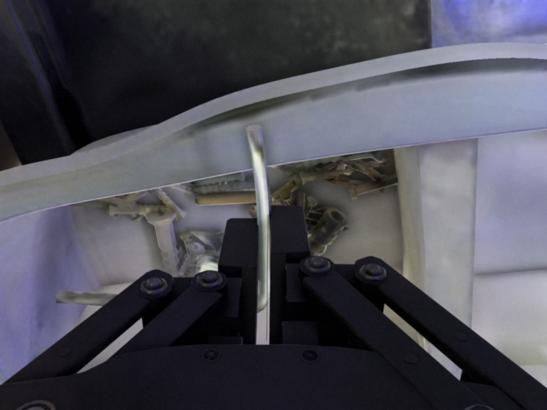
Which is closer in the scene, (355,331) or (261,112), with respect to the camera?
(355,331)

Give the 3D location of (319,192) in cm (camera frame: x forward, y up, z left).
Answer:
(22.2, 0.5, -1.7)

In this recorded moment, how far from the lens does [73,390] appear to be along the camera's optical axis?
8.4cm

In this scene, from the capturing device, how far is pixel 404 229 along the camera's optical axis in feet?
0.715

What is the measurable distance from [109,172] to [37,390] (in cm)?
7.3

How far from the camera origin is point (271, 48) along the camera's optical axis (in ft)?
0.665

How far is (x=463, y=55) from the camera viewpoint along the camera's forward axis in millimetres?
132

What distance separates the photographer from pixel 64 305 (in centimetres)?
22.6

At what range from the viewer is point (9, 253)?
0.195 metres

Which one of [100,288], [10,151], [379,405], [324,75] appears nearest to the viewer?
[379,405]

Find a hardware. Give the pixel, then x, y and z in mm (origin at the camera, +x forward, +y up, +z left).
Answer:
(108, 203), at (222, 1, 61)

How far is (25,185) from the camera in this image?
0.151 metres

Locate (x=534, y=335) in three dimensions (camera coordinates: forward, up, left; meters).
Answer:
(0.216, -0.047, -0.094)

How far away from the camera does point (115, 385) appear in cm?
8.5

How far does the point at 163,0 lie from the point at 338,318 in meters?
0.137

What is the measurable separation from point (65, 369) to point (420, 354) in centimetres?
5.5

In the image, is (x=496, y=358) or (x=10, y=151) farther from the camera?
(x=10, y=151)
